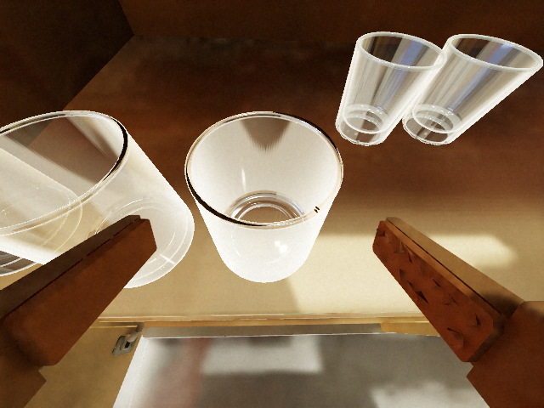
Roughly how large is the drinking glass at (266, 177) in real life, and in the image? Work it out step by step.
True size ≈ 9.2 cm
Endpoints: (237, 114), (305, 259)
Size in the image = √((305 − 237)² + (259 − 114)²) = 160 px
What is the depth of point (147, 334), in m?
0.434
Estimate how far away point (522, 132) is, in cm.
25.3
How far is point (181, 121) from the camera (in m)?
0.240
